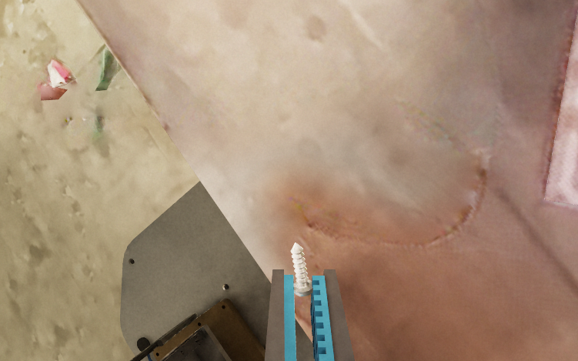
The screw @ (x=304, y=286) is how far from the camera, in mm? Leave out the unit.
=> 137
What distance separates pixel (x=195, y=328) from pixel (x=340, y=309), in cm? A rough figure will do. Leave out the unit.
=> 69
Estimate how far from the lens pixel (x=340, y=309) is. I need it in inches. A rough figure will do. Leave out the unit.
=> 5
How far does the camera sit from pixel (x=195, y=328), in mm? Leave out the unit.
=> 751
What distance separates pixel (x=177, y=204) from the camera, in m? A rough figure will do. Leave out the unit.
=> 0.75
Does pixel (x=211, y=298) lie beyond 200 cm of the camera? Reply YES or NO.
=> NO
